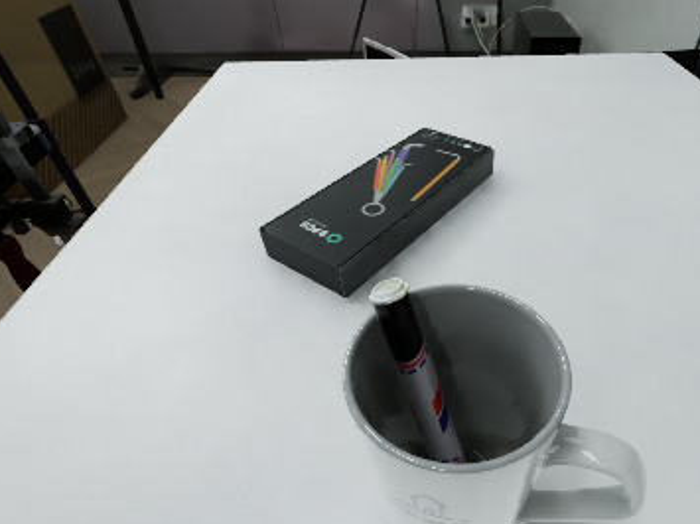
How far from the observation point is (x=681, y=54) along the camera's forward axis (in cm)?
103.5

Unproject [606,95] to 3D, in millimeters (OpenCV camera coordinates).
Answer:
(389, -253, 637)

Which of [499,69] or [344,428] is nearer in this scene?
[344,428]

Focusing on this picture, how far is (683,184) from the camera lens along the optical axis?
44.2cm

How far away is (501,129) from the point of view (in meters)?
0.586

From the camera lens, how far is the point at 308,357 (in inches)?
13.40

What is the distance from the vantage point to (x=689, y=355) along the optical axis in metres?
0.284

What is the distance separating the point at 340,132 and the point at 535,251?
0.330 m

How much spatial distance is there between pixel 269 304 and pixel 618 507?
29.0 cm

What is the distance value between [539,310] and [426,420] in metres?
0.192

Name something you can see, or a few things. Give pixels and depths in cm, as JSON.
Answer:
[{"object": "black hex key set box", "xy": [403, 184], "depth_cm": 44.5}]

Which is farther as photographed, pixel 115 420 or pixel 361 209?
pixel 361 209

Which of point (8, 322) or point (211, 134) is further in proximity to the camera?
point (211, 134)

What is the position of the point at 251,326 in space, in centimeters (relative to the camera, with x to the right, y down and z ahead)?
(-7.1, 5.0, 37.3)

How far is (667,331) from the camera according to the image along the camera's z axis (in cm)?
30.2

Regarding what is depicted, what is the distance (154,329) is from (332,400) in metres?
0.160

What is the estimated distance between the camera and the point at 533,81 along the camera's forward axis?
702mm

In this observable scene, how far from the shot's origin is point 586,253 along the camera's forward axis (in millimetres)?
381
